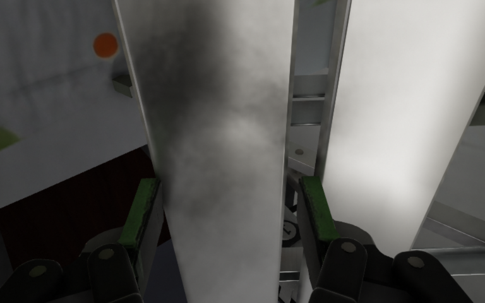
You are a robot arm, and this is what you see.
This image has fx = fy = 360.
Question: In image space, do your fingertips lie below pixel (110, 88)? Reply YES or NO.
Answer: YES

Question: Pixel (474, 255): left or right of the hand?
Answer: Right

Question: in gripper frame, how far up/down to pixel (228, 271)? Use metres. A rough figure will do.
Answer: 0.06 m down

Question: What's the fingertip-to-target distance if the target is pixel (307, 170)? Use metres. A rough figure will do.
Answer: Approx. 0.16 m

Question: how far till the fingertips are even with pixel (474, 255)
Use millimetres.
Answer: Approx. 34 mm

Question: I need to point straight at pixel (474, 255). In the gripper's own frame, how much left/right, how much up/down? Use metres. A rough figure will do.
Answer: 0.16 m right, 0.08 m down

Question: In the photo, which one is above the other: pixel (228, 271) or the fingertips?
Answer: The fingertips

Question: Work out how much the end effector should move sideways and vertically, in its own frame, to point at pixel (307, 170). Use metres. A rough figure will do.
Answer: 0.06 m right, 0.07 m down

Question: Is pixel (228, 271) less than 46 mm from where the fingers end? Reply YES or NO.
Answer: NO

